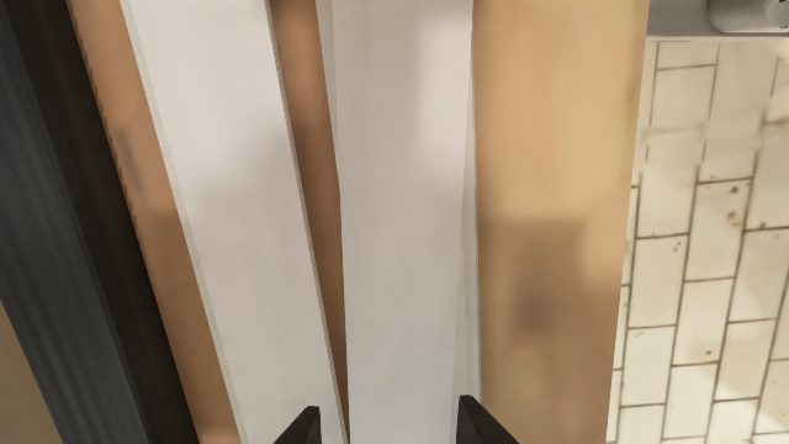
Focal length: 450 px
How far forward must the end effector still travel before its fingertips draw level with the long white strip near x=387, y=191?
=> 10 mm
How far forward must the end effector still travel before its fingertips draw level with the spot at x=136, y=342?
=> 9 mm
How far forward must the end effector still travel before its fingertips draw level with the spot at x=274, y=85?
(a) 50 mm (b) 27 mm (c) 15 mm
=> c
How far forward must the end effector still travel before its fingertips draw level with the spot at x=72, y=156?
=> 8 mm
Is the pointing axis of your fingers within 29 mm of the long white strip near x=387, y=191?
(a) Yes (b) No
=> b
